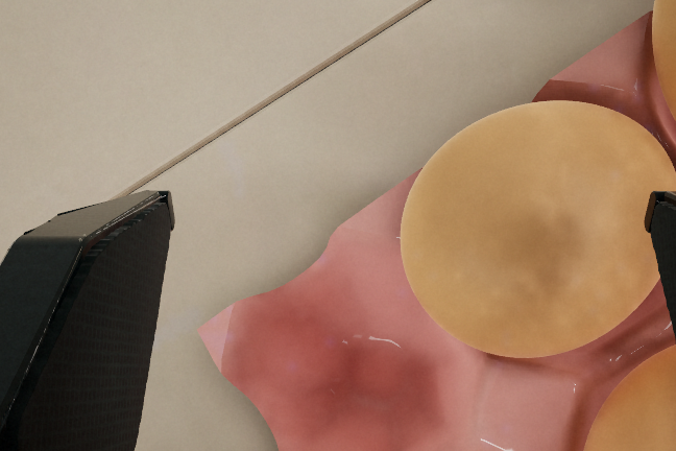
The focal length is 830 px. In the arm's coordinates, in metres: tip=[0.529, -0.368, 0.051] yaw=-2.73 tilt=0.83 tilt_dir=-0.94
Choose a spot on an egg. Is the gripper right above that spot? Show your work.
Egg: pixel (525, 182)
Where the gripper would land: (429, 234)
Gap right in the image ≈ 0.015 m
Gap up in the image ≈ 0.007 m
Image right, in the arm's axes = (cos(yaw), sin(yaw)) = (cos(-2.73), sin(-2.73)) = (-0.916, -0.400)
Image up, in the arm's axes = (-sin(yaw), cos(yaw)) = (0.400, -0.916)
Move = gap right × image right + gap up × image up = 0.015 × (-0.916, -0.400) + 0.007 × (0.400, -0.916) = (-0.011, -0.012) m
Goal = tip + move = (0.529, -0.368) + (-0.011, -0.012) = (0.518, -0.380) m
Length of the move = √((-0.011)² + (-0.012)²) = 0.016 m
Lined up (within 0.02 m)? 0.016 < 0.02, so yes
